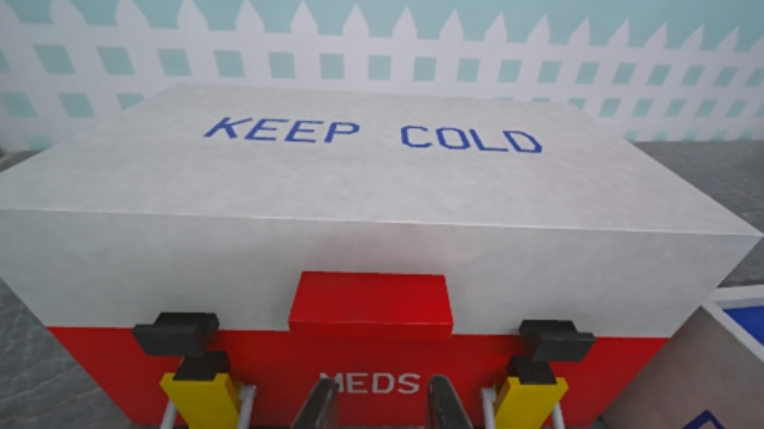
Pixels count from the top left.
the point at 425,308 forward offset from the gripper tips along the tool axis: 8 millimetres
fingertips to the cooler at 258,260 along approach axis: 20 millimetres
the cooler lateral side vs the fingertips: Left
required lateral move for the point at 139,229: Left
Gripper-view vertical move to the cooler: Up
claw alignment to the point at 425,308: Right 14 millimetres / up 25 millimetres
